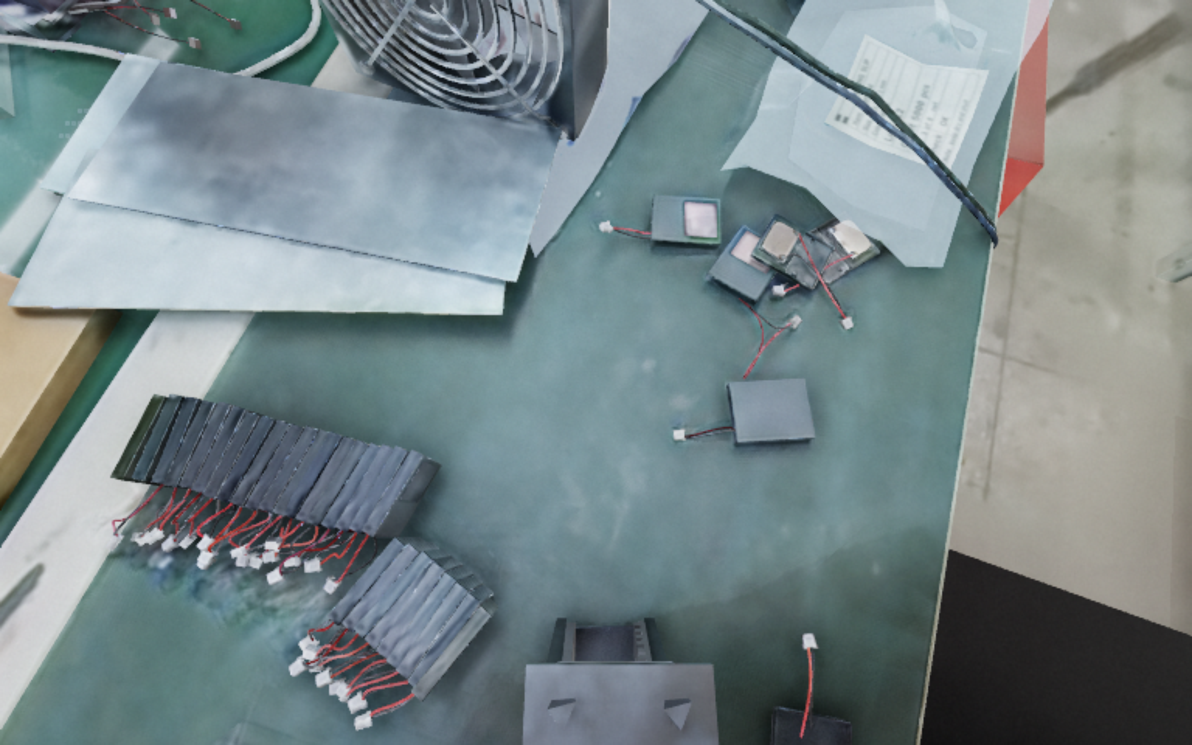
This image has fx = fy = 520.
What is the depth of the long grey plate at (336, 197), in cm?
24.0
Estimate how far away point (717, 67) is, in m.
0.267
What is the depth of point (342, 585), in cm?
19.2
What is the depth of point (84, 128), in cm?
24.3
